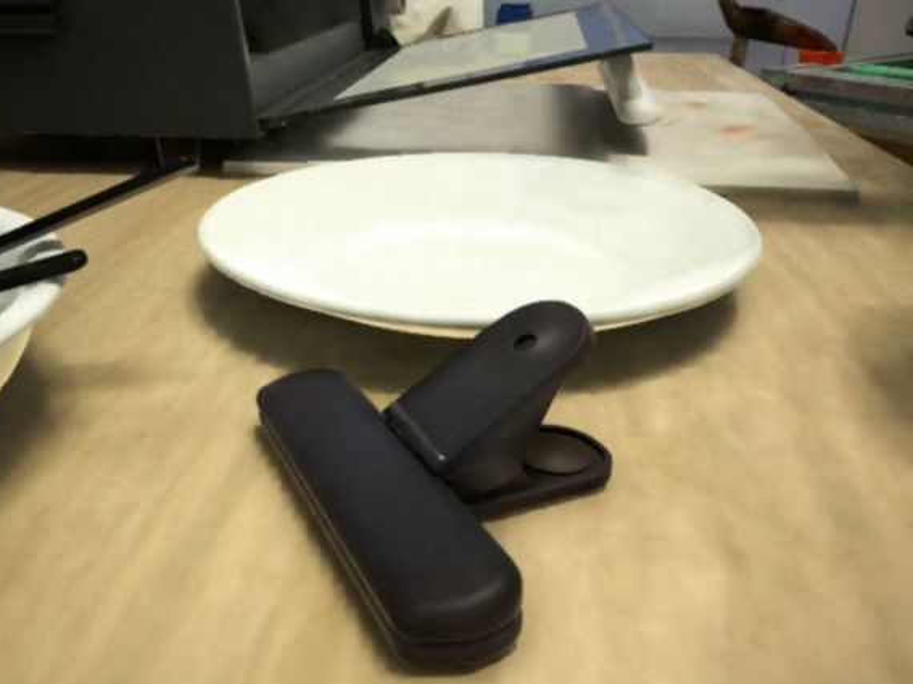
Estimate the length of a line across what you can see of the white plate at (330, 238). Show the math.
Physical size ~ 16.5 cm
Opposite edges: (200, 245), (763, 245)
Size in the image = 763 - 200 = 563 px
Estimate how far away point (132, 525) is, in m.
0.16
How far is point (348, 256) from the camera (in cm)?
27.6
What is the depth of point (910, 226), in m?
0.32
